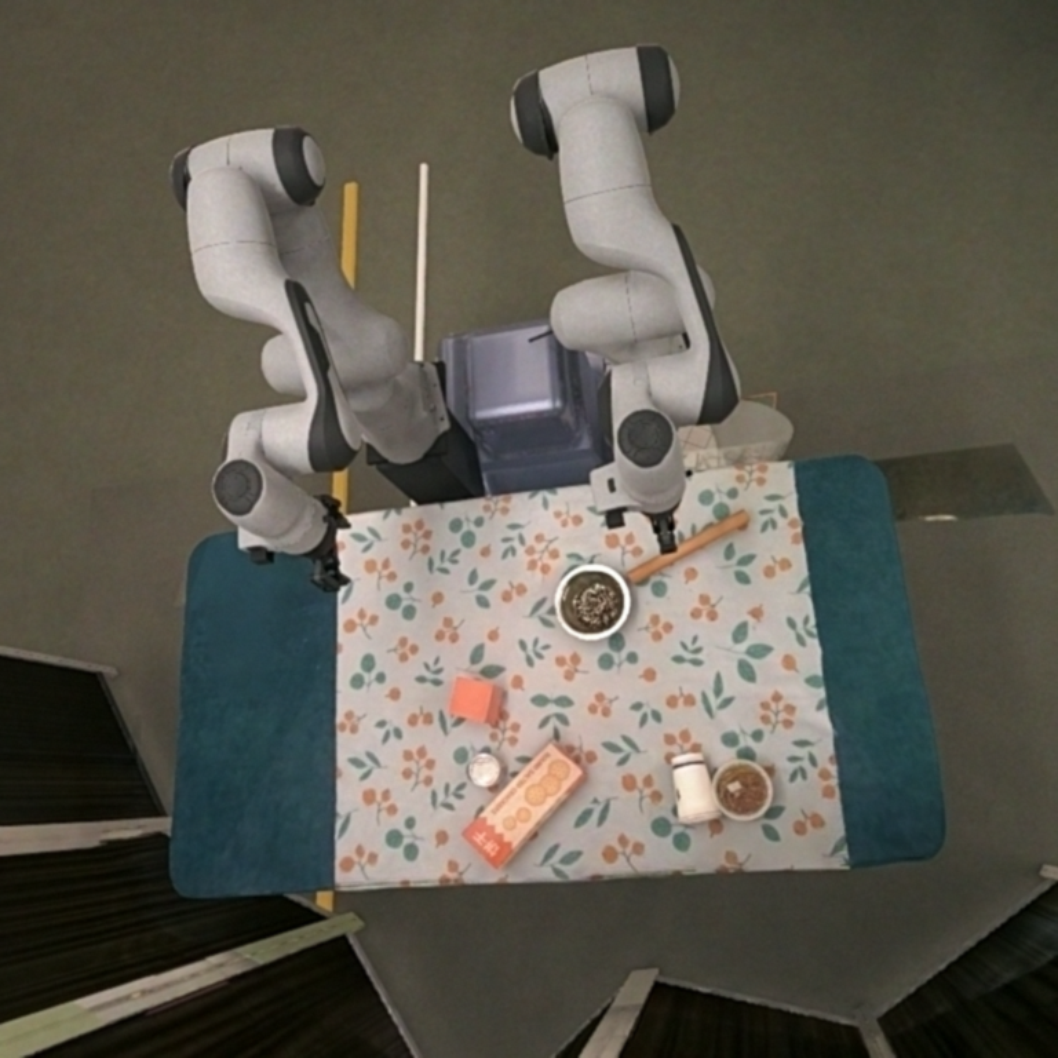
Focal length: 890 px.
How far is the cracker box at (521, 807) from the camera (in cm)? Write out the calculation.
Actual size ≈ 22.3 cm
Edge pixels: (479, 852), (571, 757)
Size in pixels = √((571 - 479)² + (852 - 757)²) = 132 px
Distance from the camera = focal length × actual size / size in pixels = 890 × 22.3 / 132 = 150.4 cm
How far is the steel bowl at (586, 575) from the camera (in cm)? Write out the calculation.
Actual size ≈ 13.4 cm
Edge pixels: (592, 564), (592, 638)
Size in pixels = 638 - 564 = 74 px
Distance from the camera = focal length × actual size / size in pixels = 890 × 13.4 / 74 = 161.2 cm
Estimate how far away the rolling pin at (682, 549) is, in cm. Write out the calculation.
Actual size ≈ 24.0 cm
Edge pixels: (629, 578), (747, 514)
Size in pixels = √((747 - 629)² + (578 - 514)²) = 134 px
Distance from the camera = focal length × actual size / size in pixels = 890 × 24.0 / 134 = 159.4 cm
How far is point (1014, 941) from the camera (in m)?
1.737
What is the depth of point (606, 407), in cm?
115.1
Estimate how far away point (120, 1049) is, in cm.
134.3
